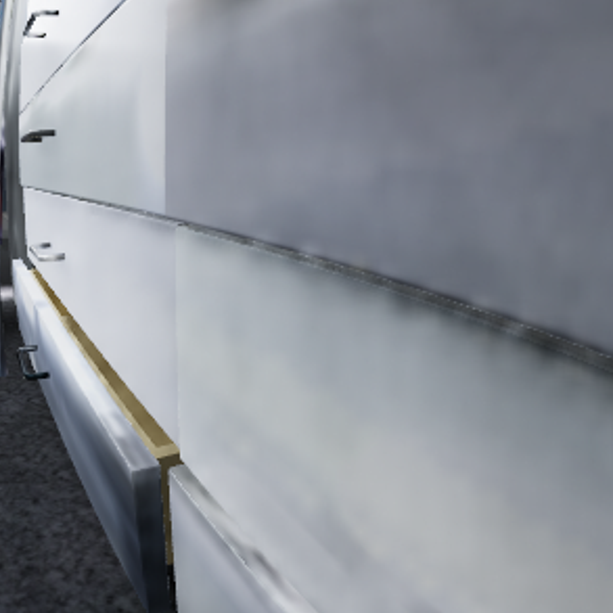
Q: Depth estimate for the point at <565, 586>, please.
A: approx. 9.2 cm
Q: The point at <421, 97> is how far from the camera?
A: approx. 10.6 cm
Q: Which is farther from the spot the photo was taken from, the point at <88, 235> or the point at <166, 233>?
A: the point at <88, 235>
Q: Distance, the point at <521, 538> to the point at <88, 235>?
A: approx. 40.7 cm
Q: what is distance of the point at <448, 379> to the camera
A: approx. 11.9 cm
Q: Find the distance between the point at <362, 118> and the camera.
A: approx. 12.2 cm
